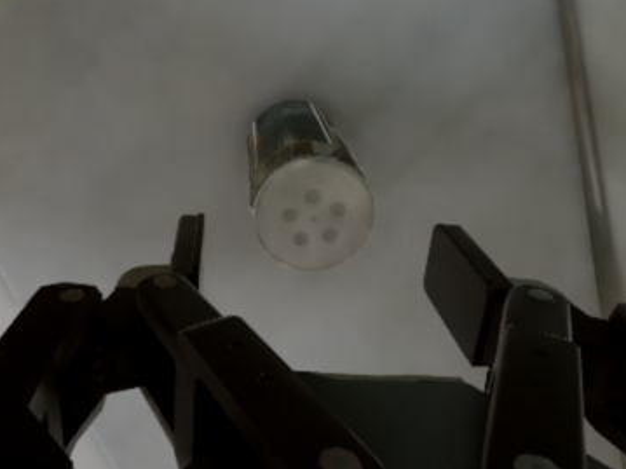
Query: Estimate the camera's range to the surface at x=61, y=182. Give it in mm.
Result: 262 millimeters
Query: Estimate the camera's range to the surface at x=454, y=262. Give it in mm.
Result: 158 millimeters
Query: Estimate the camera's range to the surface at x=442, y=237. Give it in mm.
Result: 166 millimeters
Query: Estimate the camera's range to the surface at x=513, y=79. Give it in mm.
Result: 272 millimeters
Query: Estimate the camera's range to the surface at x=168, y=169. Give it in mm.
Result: 267 millimeters
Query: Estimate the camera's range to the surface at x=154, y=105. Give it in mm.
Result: 253 millimeters
